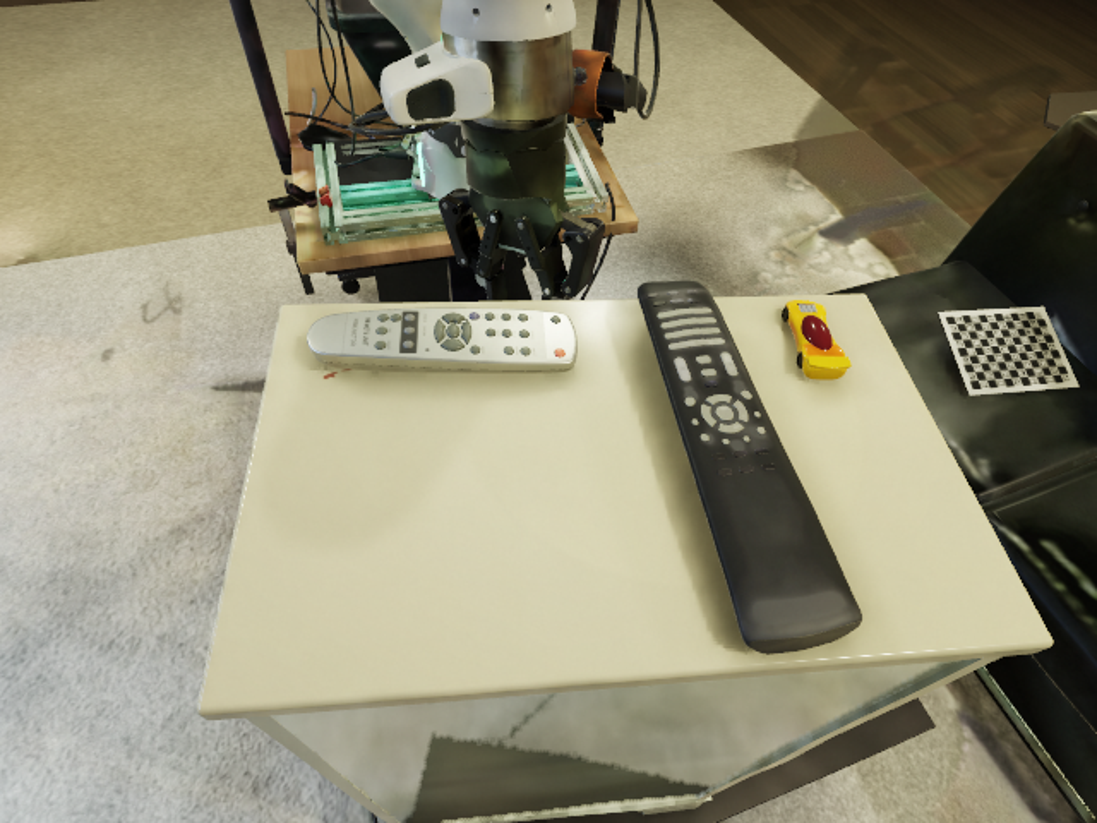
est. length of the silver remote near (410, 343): 16.7 centimetres.
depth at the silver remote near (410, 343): 39.9 centimetres.
